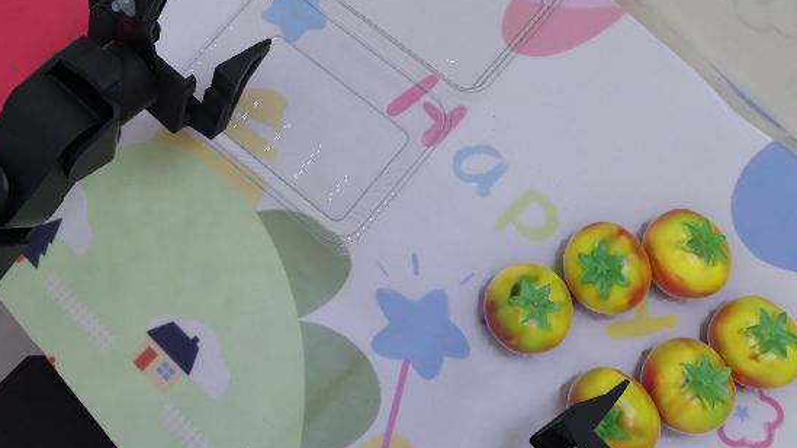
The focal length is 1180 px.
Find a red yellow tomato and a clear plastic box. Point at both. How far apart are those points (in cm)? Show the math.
Red yellow tomato: pixel (527, 313), depth ≈ 94.7 cm
Clear plastic box: pixel (289, 134), depth ≈ 107.5 cm
Gap in the image plane ≈ 23.0 cm
Depth gap = 107.5 - 94.7 = 12.8 cm
Straight-line distance = √(gap in the image plane² + depth gap²) = √(23.0² + 12.8²) = 26.3 cm
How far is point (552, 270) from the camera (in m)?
1.019
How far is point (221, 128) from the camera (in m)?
0.913
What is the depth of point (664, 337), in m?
0.993
